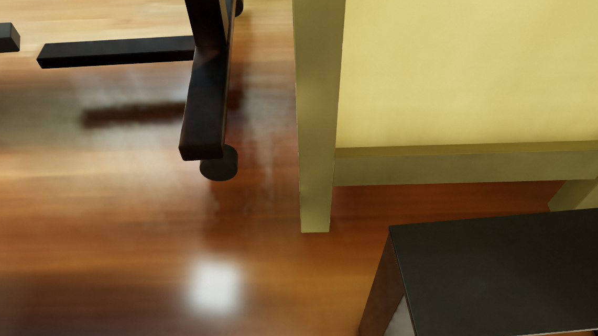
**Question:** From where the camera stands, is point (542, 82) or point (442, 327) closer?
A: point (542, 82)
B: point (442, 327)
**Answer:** B

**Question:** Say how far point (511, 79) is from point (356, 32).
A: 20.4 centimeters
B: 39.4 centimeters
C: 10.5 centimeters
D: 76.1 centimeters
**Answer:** A

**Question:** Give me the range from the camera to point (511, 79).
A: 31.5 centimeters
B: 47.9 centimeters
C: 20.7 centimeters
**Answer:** B

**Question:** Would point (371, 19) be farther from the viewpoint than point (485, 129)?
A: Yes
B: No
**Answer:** B

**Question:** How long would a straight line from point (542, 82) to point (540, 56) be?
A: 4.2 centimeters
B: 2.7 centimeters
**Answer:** A

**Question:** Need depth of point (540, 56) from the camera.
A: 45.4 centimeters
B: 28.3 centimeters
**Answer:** A

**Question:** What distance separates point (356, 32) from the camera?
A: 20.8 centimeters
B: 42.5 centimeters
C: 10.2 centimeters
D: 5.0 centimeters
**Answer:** B

